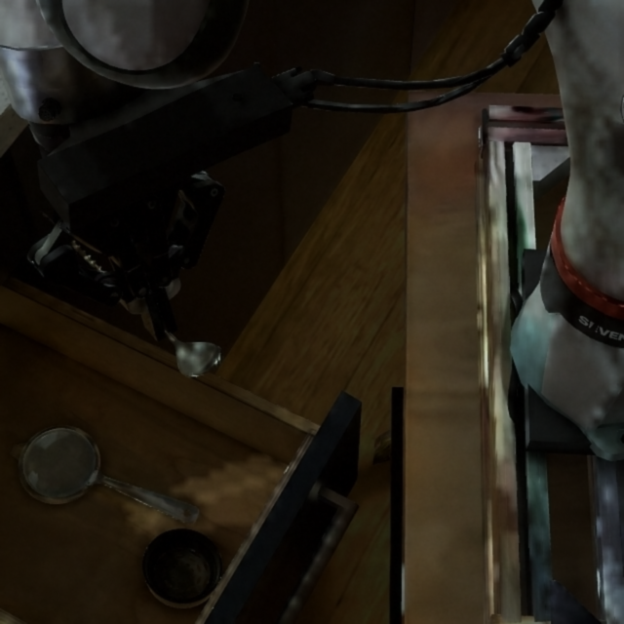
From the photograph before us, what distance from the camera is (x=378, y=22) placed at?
178.1cm

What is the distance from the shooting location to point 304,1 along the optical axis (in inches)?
58.94

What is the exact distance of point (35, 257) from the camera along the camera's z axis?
789 mm

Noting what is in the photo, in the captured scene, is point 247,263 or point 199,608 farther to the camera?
point 247,263

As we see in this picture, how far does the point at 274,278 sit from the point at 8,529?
2.536 feet

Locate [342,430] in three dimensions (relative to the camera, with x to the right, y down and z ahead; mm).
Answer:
(25, 96, 1054)

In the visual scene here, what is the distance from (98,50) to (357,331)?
1356 millimetres

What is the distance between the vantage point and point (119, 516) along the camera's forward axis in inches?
44.62

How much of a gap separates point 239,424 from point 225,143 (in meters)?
0.476

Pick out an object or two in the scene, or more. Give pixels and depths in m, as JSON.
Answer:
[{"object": "bar spoon", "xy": [192, 356], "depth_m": 0.827}, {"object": "black basket", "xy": [202, 549], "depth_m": 1.108}, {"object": "metal strainer", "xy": [45, 462], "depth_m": 1.128}]

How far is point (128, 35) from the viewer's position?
0.577 meters

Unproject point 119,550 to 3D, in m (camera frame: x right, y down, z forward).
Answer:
(-0.166, 0.205, 1.117)

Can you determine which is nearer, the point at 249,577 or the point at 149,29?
the point at 149,29

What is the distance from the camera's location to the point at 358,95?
6.017 feet

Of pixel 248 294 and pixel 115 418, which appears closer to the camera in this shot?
pixel 115 418

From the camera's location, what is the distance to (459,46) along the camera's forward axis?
220.6 centimetres

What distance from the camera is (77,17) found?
577 millimetres

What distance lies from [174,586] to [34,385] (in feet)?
0.784
